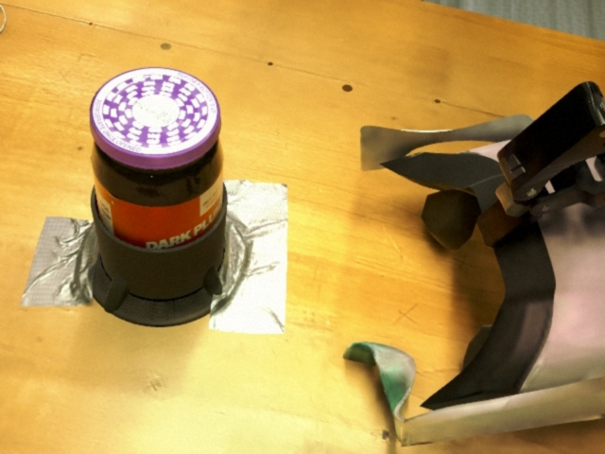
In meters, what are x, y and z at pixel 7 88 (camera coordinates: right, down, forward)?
(-0.230, -0.108, 0.538)

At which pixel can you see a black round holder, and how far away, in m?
(165,295), 0.429 m

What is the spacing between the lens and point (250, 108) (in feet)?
1.833

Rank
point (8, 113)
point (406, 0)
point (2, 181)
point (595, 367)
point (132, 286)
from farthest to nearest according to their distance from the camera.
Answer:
point (406, 0) > point (8, 113) > point (2, 181) > point (132, 286) > point (595, 367)

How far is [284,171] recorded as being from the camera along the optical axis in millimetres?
523

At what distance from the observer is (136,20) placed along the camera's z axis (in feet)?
1.988

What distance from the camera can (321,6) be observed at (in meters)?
0.653

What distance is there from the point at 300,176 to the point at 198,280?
132 millimetres

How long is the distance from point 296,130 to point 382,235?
0.379 feet

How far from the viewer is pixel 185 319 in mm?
434

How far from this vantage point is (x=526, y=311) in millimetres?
371

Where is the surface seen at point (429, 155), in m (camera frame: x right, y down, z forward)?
(0.085, -0.047, 0.458)

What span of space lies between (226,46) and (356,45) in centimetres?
11.8

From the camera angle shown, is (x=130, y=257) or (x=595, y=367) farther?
(x=130, y=257)

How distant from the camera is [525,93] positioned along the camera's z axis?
614 millimetres

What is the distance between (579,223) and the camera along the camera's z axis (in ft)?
1.253

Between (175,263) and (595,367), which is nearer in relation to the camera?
(595,367)

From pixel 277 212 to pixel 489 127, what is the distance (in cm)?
15.8
